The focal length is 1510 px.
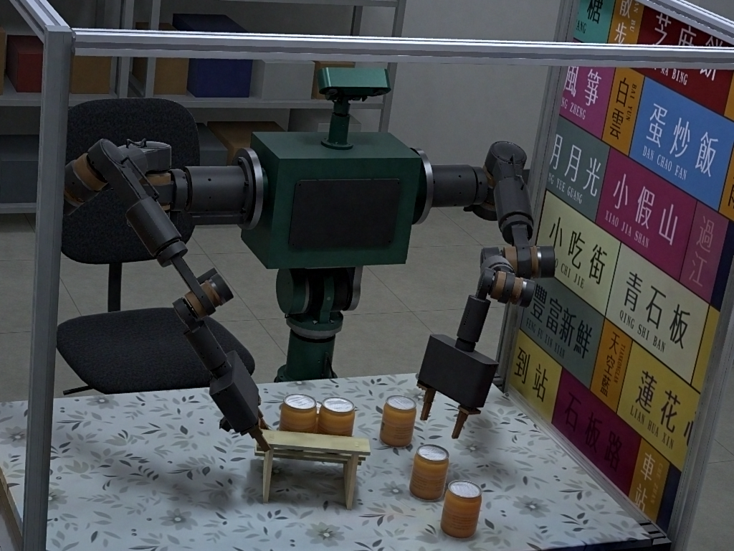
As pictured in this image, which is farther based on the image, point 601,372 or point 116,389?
point 116,389

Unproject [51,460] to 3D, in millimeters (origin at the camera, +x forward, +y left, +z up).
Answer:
(2775, 580, -339)

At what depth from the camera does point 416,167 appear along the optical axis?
123.96 inches

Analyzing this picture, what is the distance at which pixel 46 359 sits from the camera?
2.17 metres

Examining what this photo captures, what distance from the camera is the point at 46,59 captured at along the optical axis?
2001 mm

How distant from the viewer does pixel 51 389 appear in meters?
2.19

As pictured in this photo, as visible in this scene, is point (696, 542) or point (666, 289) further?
point (696, 542)

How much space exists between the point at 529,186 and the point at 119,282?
1.33m

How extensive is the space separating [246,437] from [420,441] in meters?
0.35

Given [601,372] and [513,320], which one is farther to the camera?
[513,320]

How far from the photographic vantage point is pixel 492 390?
3297 millimetres

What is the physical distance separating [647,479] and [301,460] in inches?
26.94

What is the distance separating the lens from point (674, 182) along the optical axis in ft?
9.37

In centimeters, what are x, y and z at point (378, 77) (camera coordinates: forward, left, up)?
(305.9, -2.4, 40.1)

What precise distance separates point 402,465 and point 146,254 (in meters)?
1.36

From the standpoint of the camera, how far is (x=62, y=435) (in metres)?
2.87

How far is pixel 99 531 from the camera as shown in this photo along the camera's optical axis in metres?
2.58
